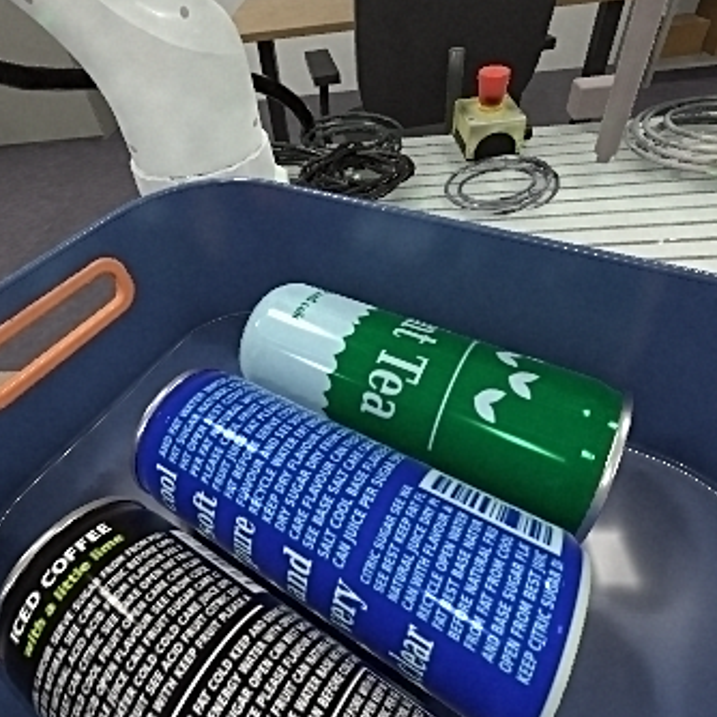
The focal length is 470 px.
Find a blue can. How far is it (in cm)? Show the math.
Position in the image: (325, 531)
Endpoints: (169, 382), (572, 664)
Size in the image = √((572 - 169)² + (664 - 382)²) = 492 px
True size ≈ 13.3 cm
Depth = focal length × true size / size in the image = 470 × 13.3 / 492 = 12.7 cm
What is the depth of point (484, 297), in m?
0.18
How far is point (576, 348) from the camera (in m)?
0.17
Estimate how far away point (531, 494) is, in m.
0.14
